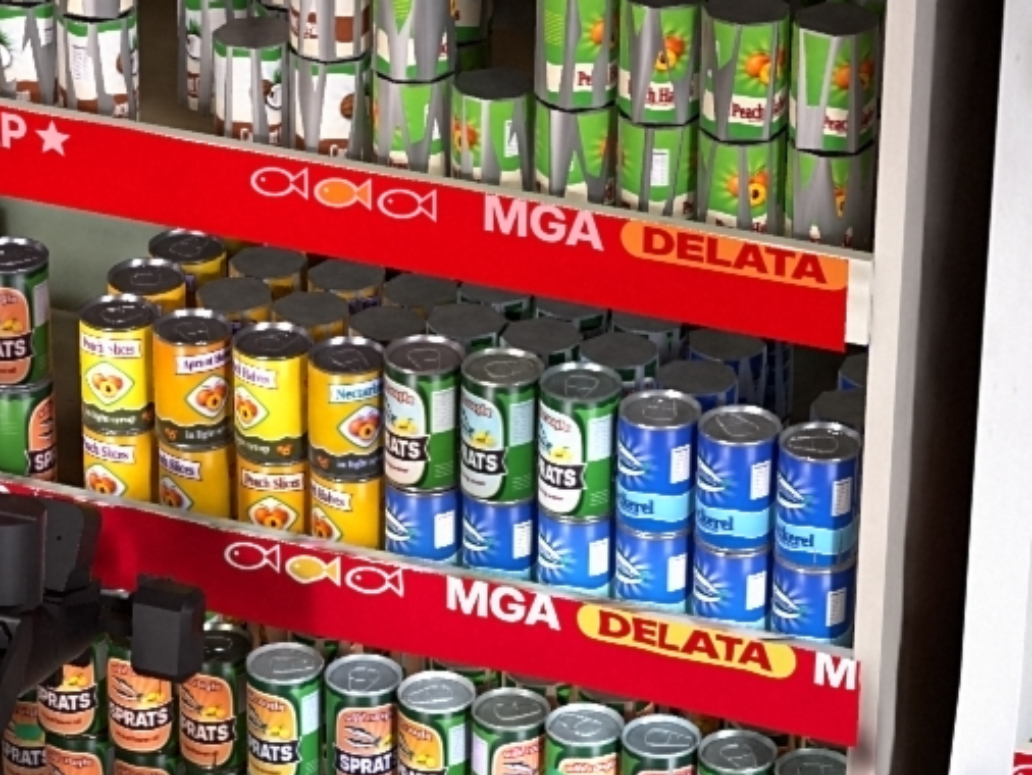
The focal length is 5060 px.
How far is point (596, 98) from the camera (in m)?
3.144
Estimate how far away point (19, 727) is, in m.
3.626
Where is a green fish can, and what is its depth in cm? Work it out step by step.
Position in the image: (574, 441)
Edges: (580, 361), (580, 522)
Size in the image = 522 − 361 = 161 px
Physical size ≈ 10.4 cm
Distance from the camera = focal length × physical size ÷ size in the image = 5060 × 10.4 ÷ 161 = 326.9 cm
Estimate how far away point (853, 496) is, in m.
3.199
